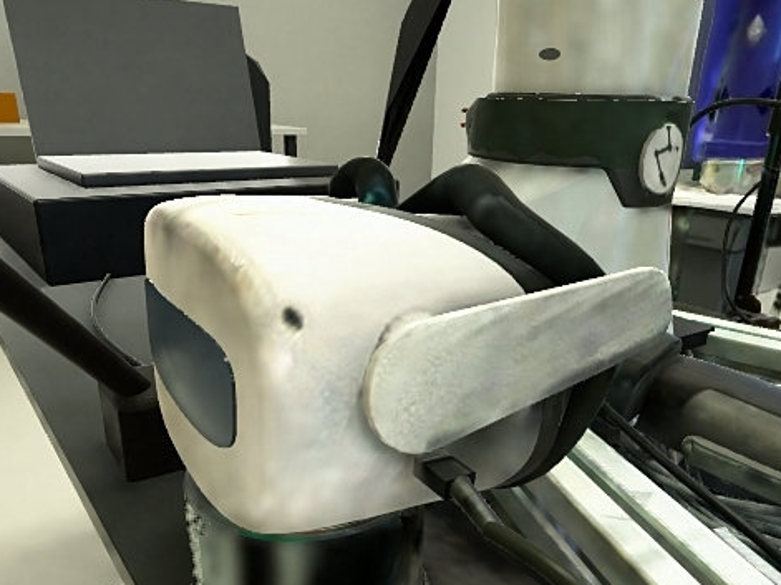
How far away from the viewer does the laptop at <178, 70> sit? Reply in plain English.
Seen from the camera, the laptop at <178, 70> lies at a depth of 100 cm.
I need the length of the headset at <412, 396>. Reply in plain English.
From one end to the other, the headset at <412, 396> is roughly 16 cm.
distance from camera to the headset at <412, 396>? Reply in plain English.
The scene depth at the headset at <412, 396> is 16 cm.
